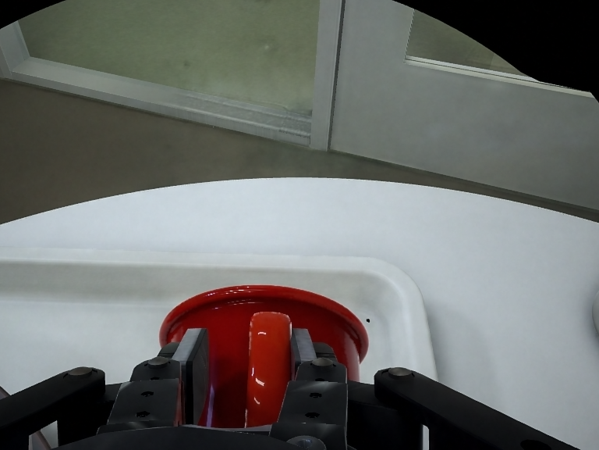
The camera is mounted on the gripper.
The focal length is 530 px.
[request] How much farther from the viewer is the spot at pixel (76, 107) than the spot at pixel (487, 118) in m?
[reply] 0.37m, approximately.
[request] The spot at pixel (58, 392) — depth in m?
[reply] 0.12m or so.
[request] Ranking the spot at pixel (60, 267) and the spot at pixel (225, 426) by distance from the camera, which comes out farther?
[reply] The spot at pixel (60, 267) is deeper.
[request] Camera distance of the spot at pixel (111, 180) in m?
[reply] About 1.49m from the camera.
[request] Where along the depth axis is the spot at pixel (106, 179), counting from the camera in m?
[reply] Its depth is about 1.49m.
